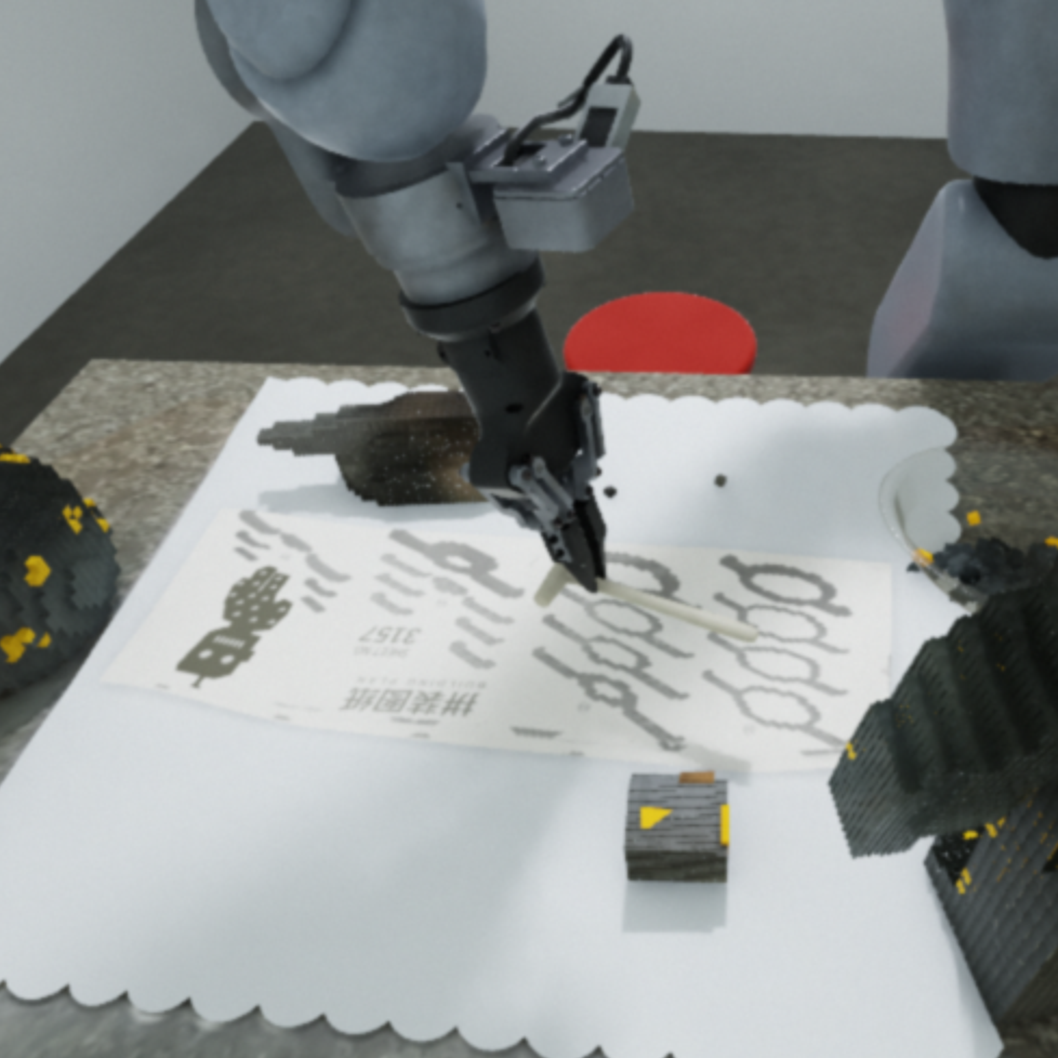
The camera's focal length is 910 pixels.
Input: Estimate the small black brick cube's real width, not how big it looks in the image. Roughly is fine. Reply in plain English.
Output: About 2 in.
